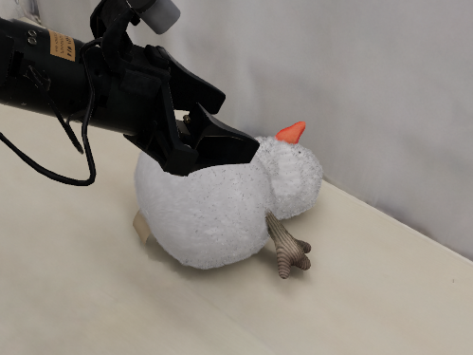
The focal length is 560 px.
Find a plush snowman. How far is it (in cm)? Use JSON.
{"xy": [203, 206], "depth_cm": 53.0}
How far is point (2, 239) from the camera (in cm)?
60.7
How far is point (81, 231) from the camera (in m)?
0.625
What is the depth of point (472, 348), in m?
0.570
